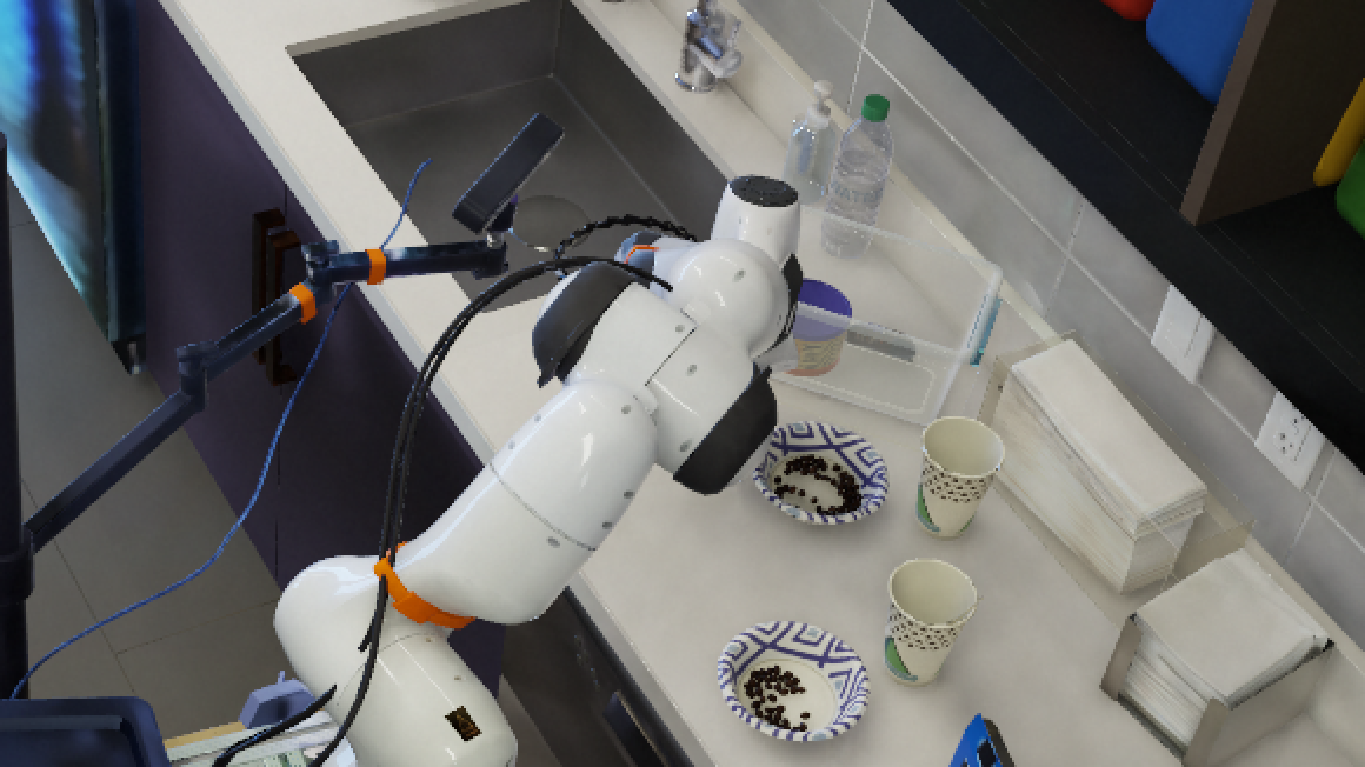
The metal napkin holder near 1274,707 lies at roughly 2.4 m from the camera.
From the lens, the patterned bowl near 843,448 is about 2.7 m away.
